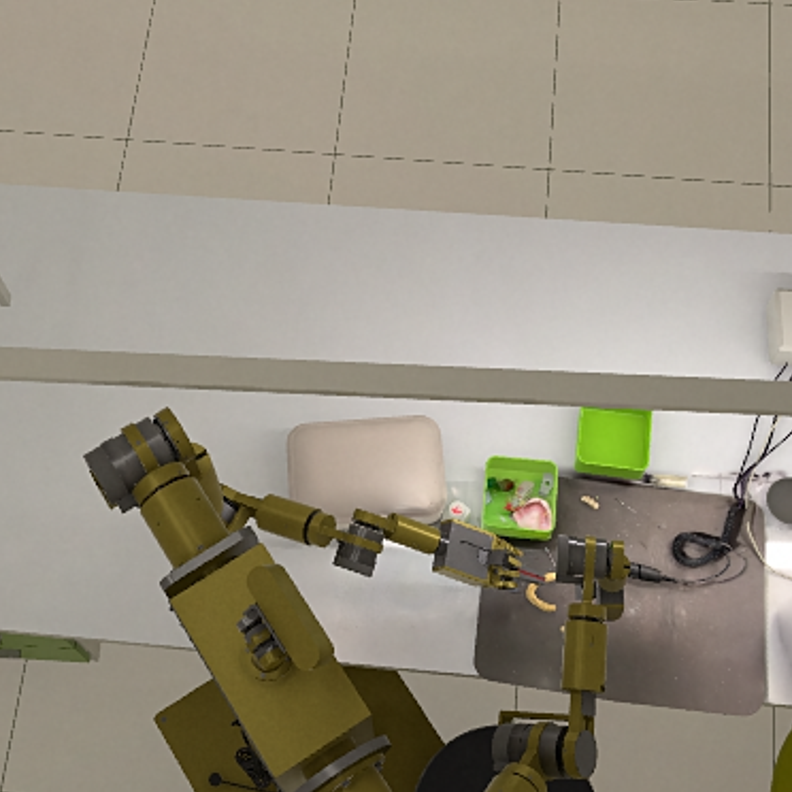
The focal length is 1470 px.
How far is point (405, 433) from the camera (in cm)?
270.0
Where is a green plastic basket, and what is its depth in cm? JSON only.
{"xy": [512, 465], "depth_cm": 275.9}
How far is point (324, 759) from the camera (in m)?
2.10
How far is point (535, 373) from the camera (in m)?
2.33
